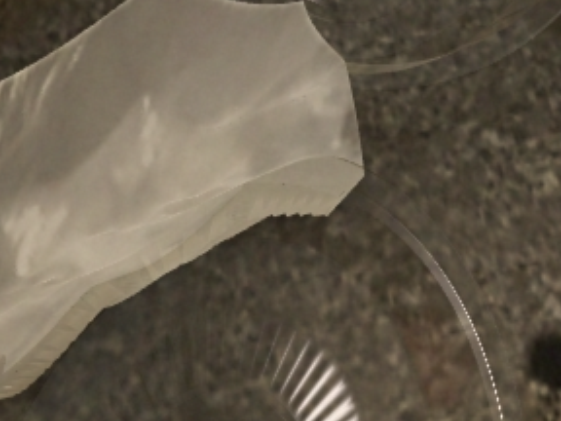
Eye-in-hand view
Prompt: Calculate the distance from the point at x=63, y=141 to the crumpled bag at x=242, y=94. Use m.
Response: about 0.045 m

Prompt: Between the point at x=297, y=20 and the point at x=20, y=88, how far is it (m)?
Response: about 0.078 m

Prompt: the camera and the crumpled bag at x=242, y=94 more than 0.1 m apart? Answer yes or no.
Response: yes

Prompt: How far does the point at x=26, y=123 lie from the point of view of this shot (m)?
Response: about 0.161 m

Prompt: What's the range from the camera to the point at x=297, y=20 (m)?
Response: about 0.166 m

